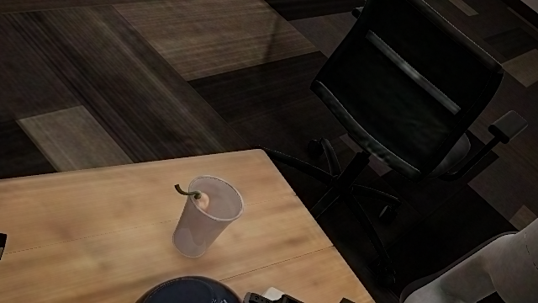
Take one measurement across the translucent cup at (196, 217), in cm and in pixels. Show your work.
Physical span ≈ 14.9 cm
Edges: (173, 243), (230, 183)
Span in the image = √((230 − 173)² + (243 − 183)²) = 83 px
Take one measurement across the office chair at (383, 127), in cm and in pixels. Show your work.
Physical span ≈ 54.0 cm
Edges: (318, 72), (448, 181)
Span in the image = √((448 − 318)² + (181 − 72)²) = 170 px
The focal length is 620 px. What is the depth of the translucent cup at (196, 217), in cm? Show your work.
Depth = focal length × physical span ÷ span in the image = 620 × 14.9 ÷ 83 = 111.3 cm
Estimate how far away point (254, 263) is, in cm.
119.1
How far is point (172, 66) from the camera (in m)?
2.494
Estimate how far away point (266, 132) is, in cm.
246.4
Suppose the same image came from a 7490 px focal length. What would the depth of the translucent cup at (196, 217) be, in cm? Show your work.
Depth = focal length × physical span ÷ span in the image = 7490 × 14.9 ÷ 83 = 1344.6 cm
